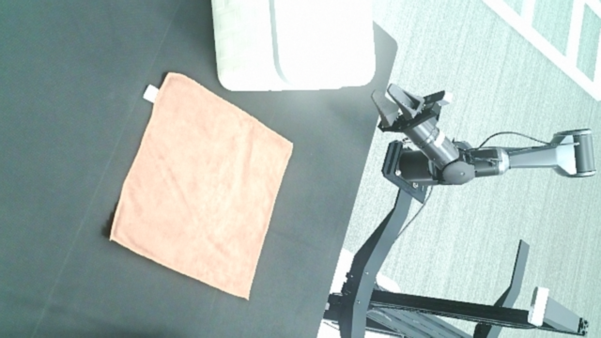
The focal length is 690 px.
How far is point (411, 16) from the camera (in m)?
2.966
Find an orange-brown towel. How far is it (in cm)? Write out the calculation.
Pixel: (190, 170)
Edge pixels: (174, 270), (224, 100)
Size in pixels = √((224 - 174)² + (270 - 100)²) = 177 px
Actual size ≈ 34.2 cm
Depth = focal length · actual size / size in pixels = 690 · 34.2 / 177 = 133.3 cm
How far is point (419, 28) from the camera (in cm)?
299.9
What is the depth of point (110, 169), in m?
1.201
